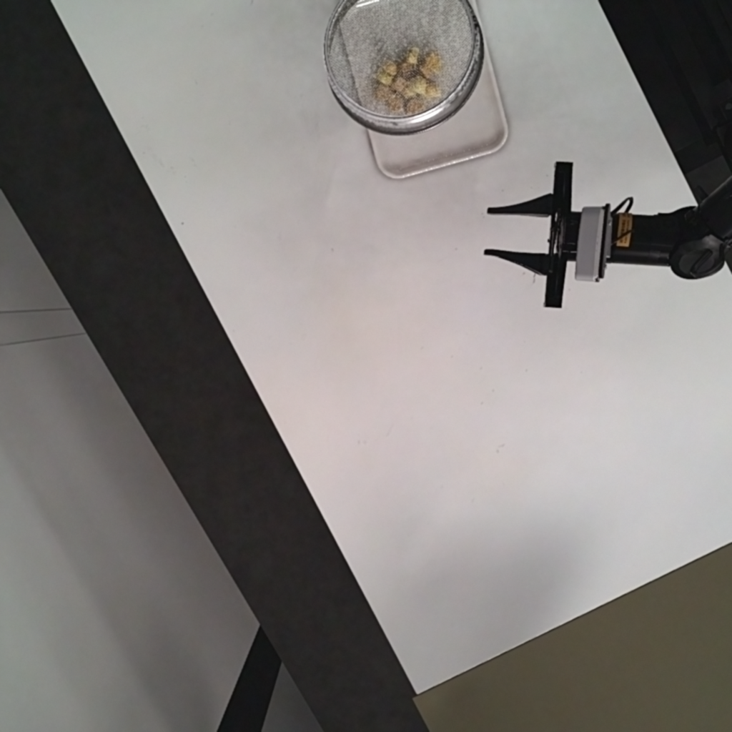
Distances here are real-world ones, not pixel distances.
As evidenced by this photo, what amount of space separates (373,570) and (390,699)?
93.0 centimetres

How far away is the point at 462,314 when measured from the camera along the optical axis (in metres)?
1.33

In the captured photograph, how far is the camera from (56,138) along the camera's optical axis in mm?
2070

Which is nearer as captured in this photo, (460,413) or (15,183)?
(460,413)

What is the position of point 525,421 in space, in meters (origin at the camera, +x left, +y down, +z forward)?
(-0.236, 0.082, 1.336)

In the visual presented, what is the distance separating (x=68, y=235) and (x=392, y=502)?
1151mm

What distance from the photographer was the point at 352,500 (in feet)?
4.44

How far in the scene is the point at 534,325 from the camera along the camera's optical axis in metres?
1.32

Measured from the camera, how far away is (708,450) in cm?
133.1

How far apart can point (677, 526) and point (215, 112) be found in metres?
0.91

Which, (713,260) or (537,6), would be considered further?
(537,6)

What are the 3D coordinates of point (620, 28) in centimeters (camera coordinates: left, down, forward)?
(-51.4, -68.3, 182.5)

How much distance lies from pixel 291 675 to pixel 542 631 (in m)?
0.97

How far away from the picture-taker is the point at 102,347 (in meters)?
2.11

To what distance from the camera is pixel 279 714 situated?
1.96 meters

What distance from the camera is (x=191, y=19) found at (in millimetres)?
1304

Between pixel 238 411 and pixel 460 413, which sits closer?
pixel 460 413
